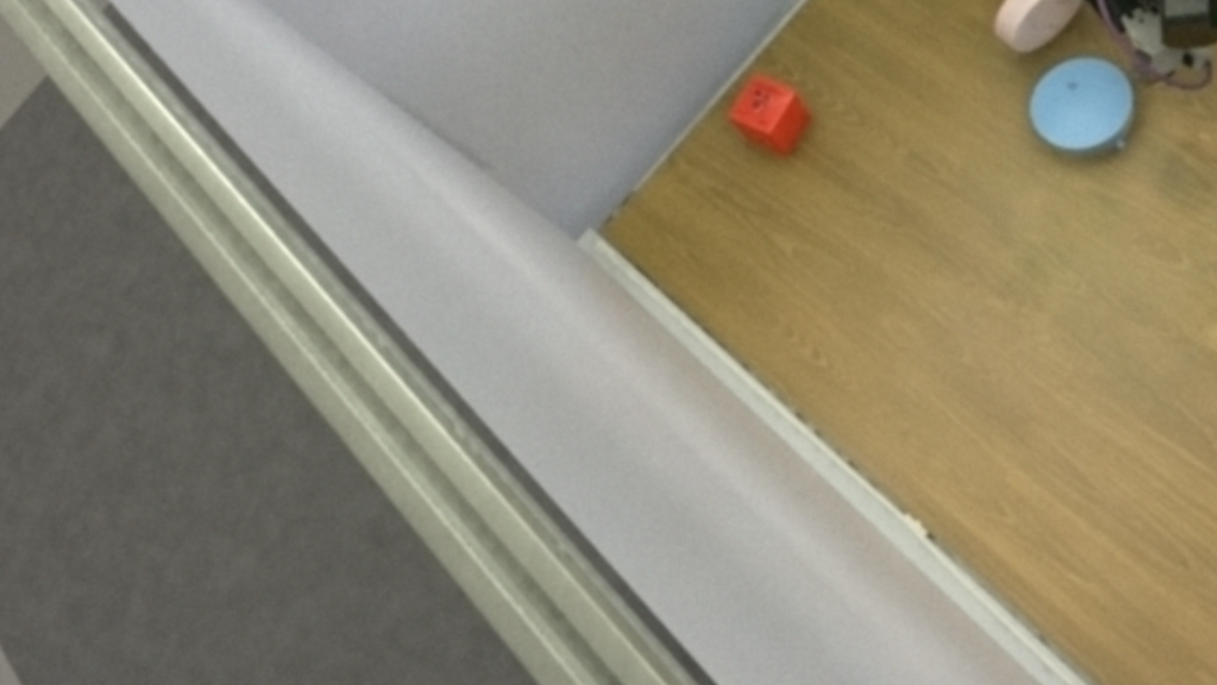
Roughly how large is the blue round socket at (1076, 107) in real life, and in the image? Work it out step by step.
Real span ≈ 10.5 cm
Opposite edges: (1030, 107), (1133, 107)
Span in the image = 1133 − 1030 = 103 px
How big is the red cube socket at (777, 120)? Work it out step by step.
Real span ≈ 8.2 cm
Opposite edges: (740, 97), (800, 134)
Span in the image = √((800 − 740)² + (134 − 97)²) = 70 px
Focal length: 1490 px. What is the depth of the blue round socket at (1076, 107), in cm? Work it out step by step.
Depth = focal length × real span ÷ span in the image = 1490 × 10.5 ÷ 103 = 151.9 cm
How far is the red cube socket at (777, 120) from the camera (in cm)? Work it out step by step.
Depth = focal length × real span ÷ span in the image = 1490 × 8.2 ÷ 70 = 174.5 cm
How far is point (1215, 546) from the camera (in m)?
1.378
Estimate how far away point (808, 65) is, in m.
1.760
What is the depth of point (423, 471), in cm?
50.5
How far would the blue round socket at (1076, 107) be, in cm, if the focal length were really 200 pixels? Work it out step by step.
Depth = focal length × real span ÷ span in the image = 200 × 10.5 ÷ 103 = 20.4 cm
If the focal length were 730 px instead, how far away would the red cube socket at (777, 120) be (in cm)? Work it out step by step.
Depth = focal length × real span ÷ span in the image = 730 × 8.2 ÷ 70 = 85.5 cm
